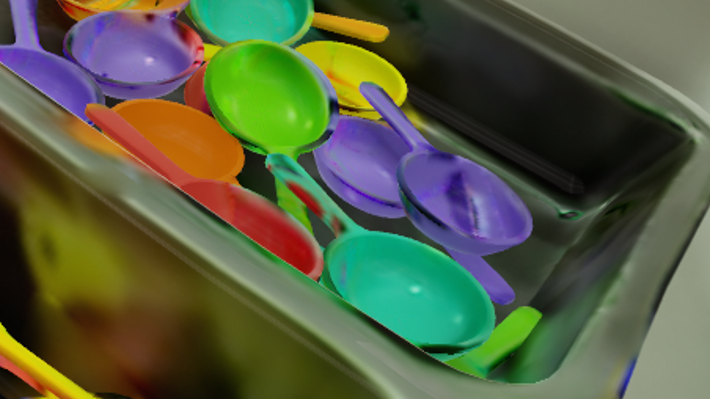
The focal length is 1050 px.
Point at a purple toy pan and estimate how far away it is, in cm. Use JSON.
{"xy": [173, 47], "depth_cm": 34.7}
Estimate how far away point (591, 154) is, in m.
0.37
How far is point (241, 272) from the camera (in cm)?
20.5
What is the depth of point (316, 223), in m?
0.31
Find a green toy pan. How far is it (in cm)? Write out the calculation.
Pixel: (272, 110)
Edges: (221, 48), (320, 147)
Apparent size = √((320 − 221)² + (147 − 48)²) = 140 px
True size ≈ 4.4 cm
Depth = focal length × true size ÷ apparent size = 1050 × 4.4 ÷ 140 = 33.0 cm
